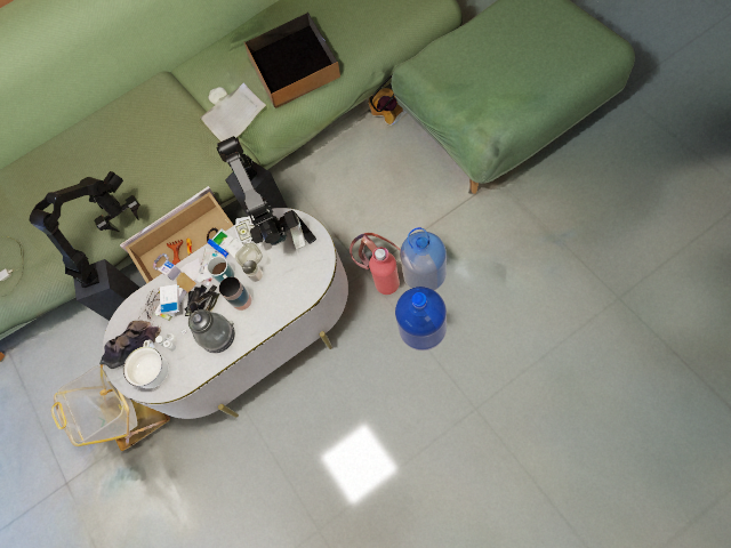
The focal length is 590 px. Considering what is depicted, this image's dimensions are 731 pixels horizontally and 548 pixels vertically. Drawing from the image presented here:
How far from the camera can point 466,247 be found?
2740 millimetres

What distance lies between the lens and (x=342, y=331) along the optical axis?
265.0cm

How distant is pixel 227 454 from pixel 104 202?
115.0 centimetres

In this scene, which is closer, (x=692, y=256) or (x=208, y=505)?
(x=208, y=505)

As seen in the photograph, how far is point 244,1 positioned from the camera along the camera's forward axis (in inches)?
113.43

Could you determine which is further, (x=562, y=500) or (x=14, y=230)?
(x=14, y=230)

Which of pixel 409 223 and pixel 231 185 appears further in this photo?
pixel 409 223

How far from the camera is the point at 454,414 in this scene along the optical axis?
2.443 metres

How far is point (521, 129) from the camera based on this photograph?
8.243 ft

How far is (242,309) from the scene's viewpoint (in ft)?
7.325

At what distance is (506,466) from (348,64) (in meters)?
1.901

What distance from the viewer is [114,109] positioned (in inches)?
109.95

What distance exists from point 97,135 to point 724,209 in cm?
289.5

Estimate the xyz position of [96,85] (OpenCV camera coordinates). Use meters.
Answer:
(-1.251, -0.879, 2.737)

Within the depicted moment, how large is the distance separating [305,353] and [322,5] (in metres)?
1.706

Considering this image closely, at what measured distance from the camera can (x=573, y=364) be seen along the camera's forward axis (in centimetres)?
246.3

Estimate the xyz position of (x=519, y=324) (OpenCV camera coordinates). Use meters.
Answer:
(0.669, 0.221, 2.561)
